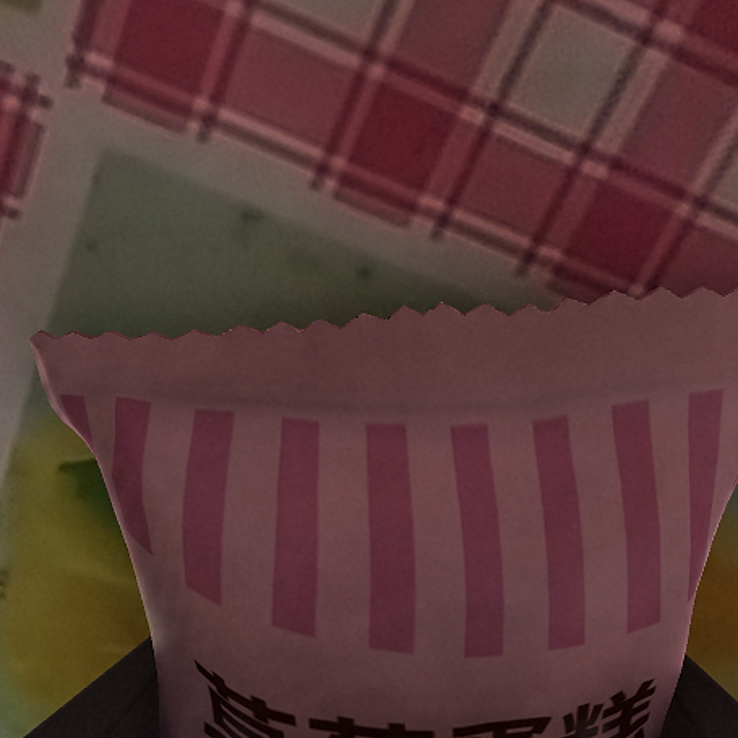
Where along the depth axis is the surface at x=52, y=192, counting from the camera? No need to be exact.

It's roughly 0.11 m from the lens.

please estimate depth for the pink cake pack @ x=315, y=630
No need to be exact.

0.07 m or so.

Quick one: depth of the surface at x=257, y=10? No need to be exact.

Looks like 0.10 m.

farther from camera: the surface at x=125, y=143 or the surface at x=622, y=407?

I'd go with the surface at x=125, y=143.

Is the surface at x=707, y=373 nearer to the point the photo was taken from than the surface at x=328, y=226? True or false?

true

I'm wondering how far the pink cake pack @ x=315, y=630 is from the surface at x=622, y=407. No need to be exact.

approx 0.03 m

